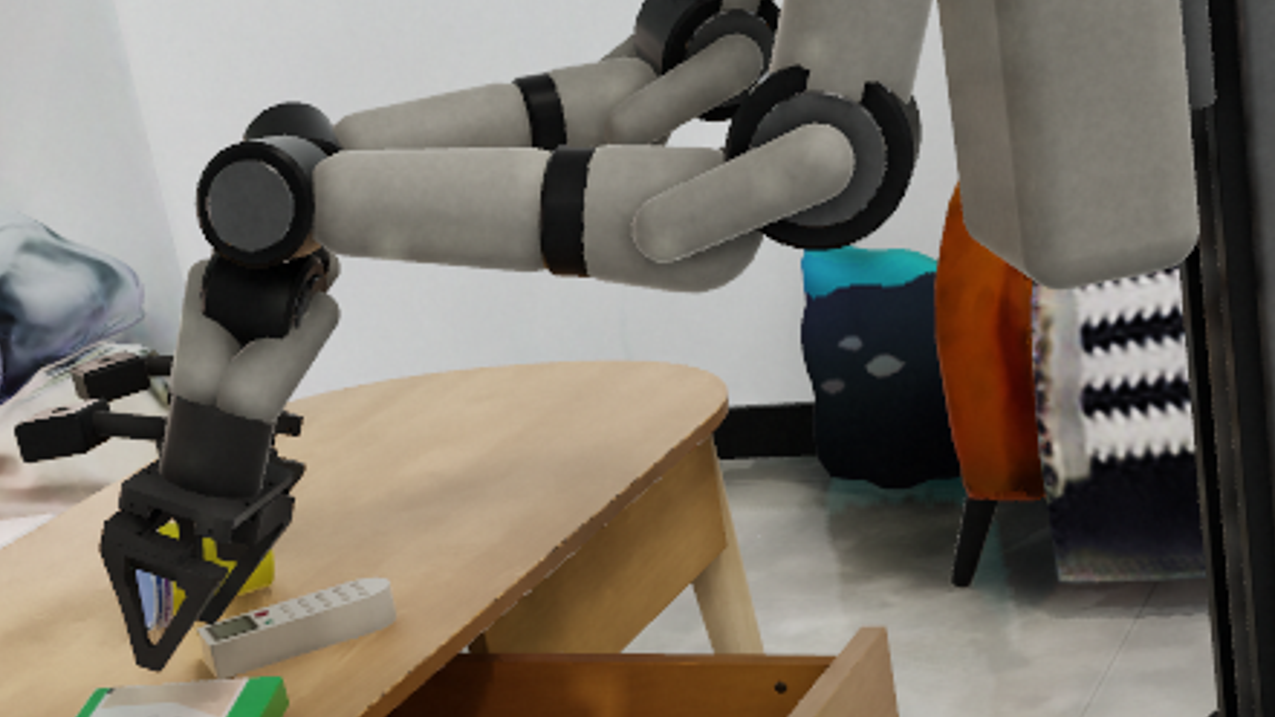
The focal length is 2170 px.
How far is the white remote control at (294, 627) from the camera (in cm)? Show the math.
Actual span ≈ 12.4 cm
Opposite edges: (202, 656), (392, 598)
Apparent span = sqrt((392 - 202)^2 + (656 - 598)^2) = 199 px
Distance from the camera = focal length * actual span / apparent span = 2170 * 12.4 / 199 = 135.2 cm
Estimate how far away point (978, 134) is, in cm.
120.4
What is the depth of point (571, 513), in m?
1.503
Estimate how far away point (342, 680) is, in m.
1.291
